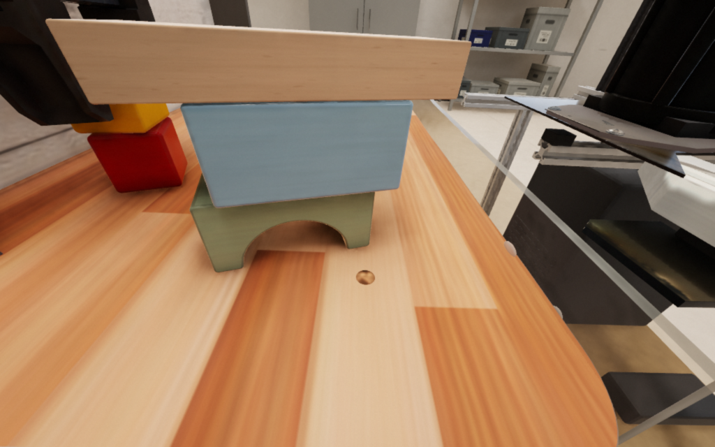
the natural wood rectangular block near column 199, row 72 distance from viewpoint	5.7 cm
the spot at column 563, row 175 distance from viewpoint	41.7 cm
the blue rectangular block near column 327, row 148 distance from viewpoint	7.5 cm
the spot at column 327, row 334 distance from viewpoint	7.9 cm
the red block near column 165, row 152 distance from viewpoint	13.1 cm
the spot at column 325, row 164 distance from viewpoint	7.8 cm
